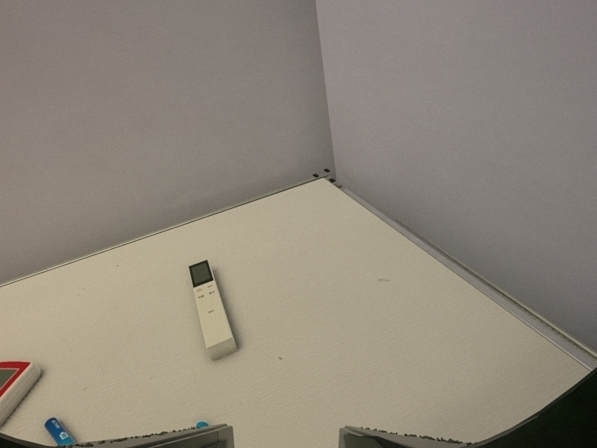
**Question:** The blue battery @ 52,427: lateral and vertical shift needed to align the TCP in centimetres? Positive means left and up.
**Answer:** [22, -19]

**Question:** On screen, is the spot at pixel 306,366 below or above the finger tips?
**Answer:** above

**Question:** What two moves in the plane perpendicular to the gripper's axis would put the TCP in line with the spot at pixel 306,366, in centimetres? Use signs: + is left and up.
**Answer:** [-1, -15]

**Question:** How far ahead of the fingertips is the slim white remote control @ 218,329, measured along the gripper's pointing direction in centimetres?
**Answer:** 26

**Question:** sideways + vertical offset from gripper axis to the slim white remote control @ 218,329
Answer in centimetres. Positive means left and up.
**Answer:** [8, -13]

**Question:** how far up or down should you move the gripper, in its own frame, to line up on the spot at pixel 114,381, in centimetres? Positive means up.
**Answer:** -18

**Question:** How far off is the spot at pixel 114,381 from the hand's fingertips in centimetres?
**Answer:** 35

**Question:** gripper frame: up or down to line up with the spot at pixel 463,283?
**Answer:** down

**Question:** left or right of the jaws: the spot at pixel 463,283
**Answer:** right

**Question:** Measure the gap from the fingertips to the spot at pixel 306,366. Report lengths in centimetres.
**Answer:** 27

